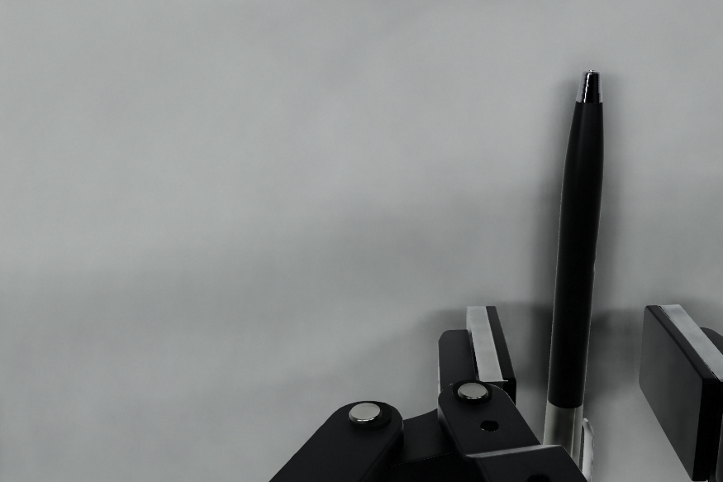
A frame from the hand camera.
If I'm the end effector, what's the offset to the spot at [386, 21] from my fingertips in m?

0.041 m left, 0.072 m up, 0.005 m forward

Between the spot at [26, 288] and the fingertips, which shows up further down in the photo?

the fingertips

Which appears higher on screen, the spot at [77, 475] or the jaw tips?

the jaw tips

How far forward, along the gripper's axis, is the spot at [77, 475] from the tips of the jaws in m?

0.006 m

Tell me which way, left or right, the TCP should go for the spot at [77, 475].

left

